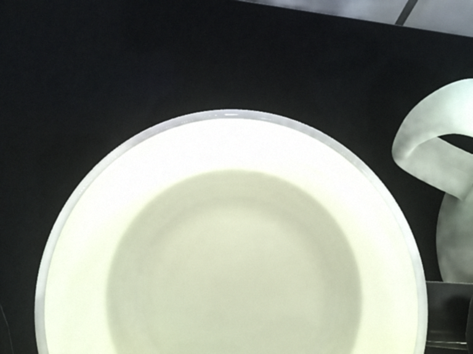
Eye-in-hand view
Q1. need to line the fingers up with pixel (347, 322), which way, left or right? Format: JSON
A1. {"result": "right"}

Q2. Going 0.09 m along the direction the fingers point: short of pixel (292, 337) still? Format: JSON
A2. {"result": false}

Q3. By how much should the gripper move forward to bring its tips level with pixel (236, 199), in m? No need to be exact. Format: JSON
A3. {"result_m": 0.09}

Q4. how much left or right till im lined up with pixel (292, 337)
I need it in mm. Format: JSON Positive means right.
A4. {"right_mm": 20}

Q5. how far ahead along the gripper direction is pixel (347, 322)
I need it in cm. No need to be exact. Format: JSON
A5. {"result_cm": 6}

